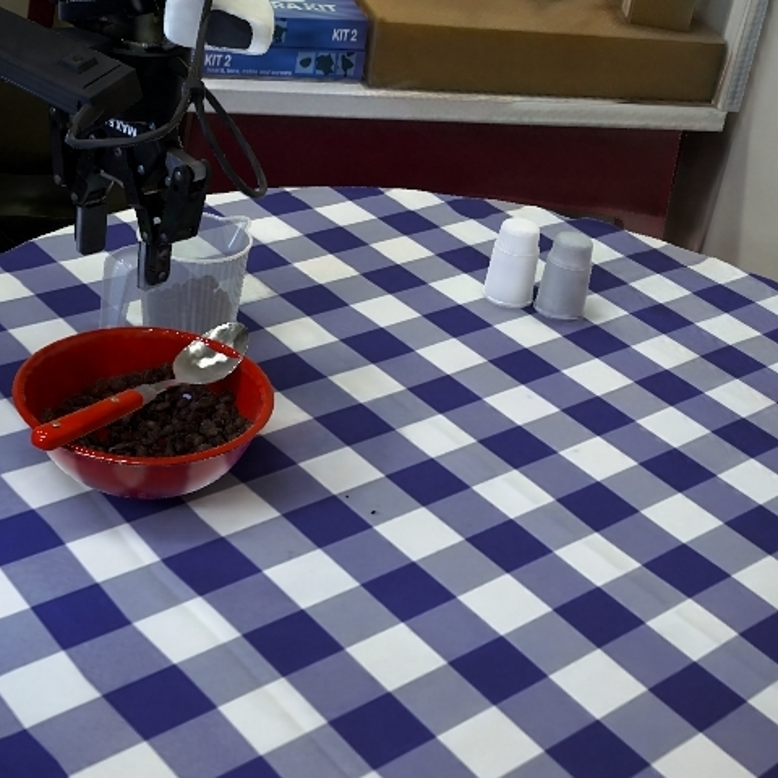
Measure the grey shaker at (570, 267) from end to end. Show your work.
Actual size ≈ 7.7 cm
Edge pixels: (555, 320), (581, 233)
Apparent size = √((581 - 555)² + (320 - 233)²) = 91 px
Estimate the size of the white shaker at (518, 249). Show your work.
Actual size ≈ 7.6 cm
Edge pixels: (504, 306), (526, 218)
Apparent size = √((526 - 504)² + (306 - 218)²) = 91 px
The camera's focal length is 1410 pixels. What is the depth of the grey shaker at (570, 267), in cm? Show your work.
Depth = focal length × actual size / apparent size = 1410 × 7.7 / 91 = 119.3 cm
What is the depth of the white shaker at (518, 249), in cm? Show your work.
Depth = focal length × actual size / apparent size = 1410 × 7.6 / 91 = 117.8 cm
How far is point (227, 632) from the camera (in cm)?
80.3
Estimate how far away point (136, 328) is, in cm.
96.3
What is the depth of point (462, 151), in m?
1.692
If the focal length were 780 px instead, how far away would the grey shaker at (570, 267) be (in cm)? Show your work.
Depth = focal length × actual size / apparent size = 780 × 7.7 / 91 = 66.0 cm
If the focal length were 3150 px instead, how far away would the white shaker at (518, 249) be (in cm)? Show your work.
Depth = focal length × actual size / apparent size = 3150 × 7.6 / 91 = 263.1 cm
